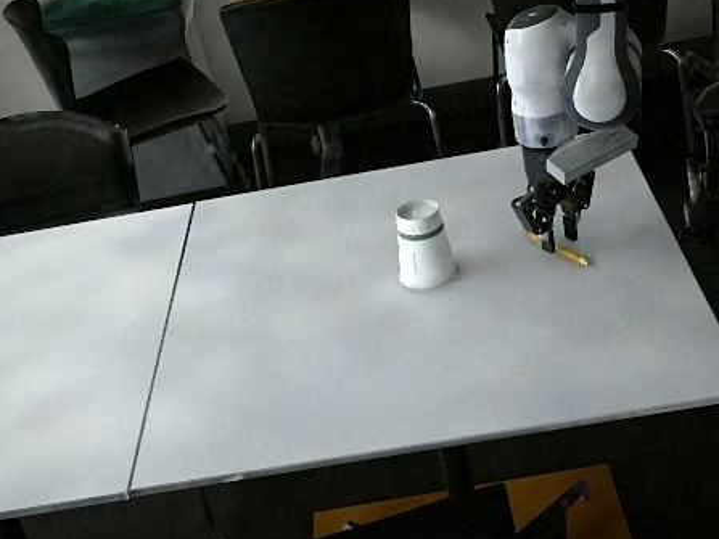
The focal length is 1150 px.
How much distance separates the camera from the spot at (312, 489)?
2.45 m

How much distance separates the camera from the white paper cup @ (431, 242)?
1.64 m

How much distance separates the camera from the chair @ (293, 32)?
2.78 m

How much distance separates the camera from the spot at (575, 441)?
2.42 m

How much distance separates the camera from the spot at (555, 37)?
1.49 m

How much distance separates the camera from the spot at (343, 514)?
2.37 m

